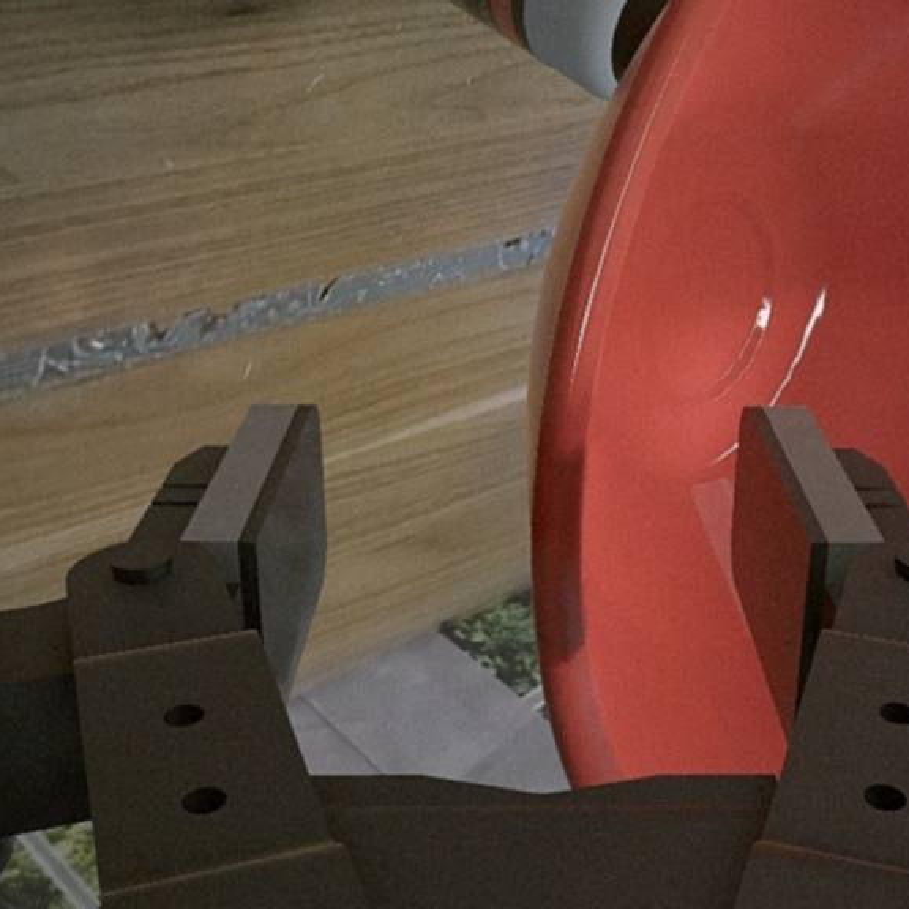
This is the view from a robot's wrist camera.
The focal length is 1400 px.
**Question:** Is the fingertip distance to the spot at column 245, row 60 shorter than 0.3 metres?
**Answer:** No.

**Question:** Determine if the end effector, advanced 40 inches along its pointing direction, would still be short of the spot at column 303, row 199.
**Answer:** No.

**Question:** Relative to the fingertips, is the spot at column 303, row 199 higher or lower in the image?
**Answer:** The spot at column 303, row 199 is higher in the image.

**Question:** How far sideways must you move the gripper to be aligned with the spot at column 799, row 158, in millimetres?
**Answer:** Maybe 45 millimetres to the right.

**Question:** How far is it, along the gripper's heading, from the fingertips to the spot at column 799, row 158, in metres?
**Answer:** About 0.085 metres, forward only.

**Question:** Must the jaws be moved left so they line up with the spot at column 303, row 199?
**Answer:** Yes.

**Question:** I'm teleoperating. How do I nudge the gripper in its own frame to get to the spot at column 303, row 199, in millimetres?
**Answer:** Shift 89 millimetres to the left, 64 millimetres down and 434 millimetres forward.

